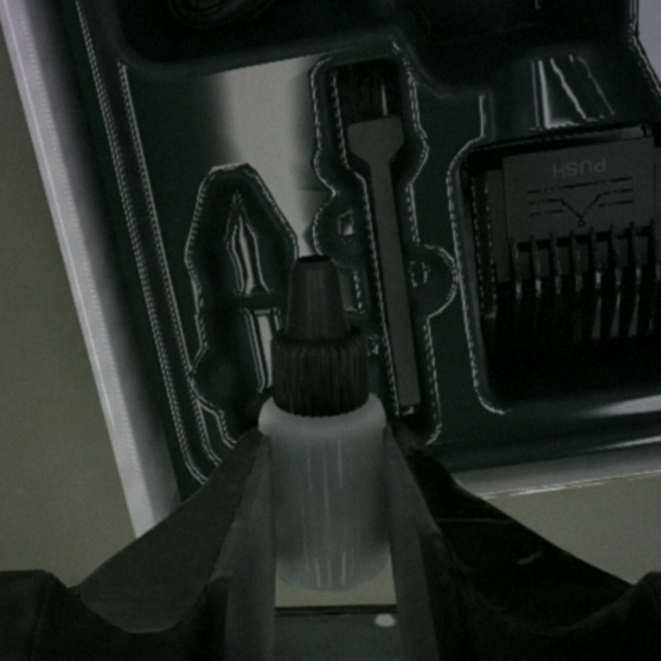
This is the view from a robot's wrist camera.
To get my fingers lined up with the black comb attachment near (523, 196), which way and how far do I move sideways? 4.8 cm right
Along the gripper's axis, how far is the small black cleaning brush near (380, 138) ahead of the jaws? 6.7 cm
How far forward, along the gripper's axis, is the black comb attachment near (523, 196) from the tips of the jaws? 6.6 cm
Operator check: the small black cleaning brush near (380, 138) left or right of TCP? right
